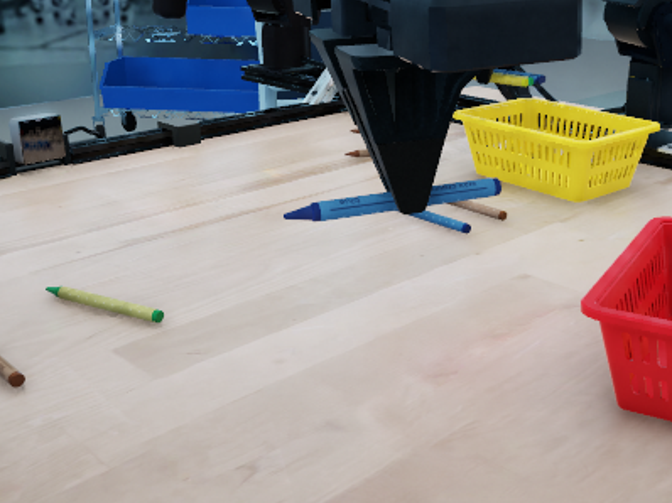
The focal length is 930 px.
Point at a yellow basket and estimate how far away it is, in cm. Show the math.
Pixel: (573, 167)
Opposite edges: (464, 131), (636, 166)
Size in pixels = sqrt((636 - 464)**2 + (166 - 131)**2) = 176 px
Actual size ~ 15.8 cm
Distance = focal length * actual size / size in pixels = 930 * 15.8 / 176 = 83.5 cm
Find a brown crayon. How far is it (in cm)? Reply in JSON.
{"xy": [9, 373], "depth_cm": 47.7}
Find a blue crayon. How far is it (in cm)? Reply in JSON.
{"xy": [333, 210], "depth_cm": 36.4}
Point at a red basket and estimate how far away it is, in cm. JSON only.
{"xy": [640, 331], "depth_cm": 43.9}
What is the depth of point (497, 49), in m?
0.276
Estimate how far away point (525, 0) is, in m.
0.276
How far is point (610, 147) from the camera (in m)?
0.786
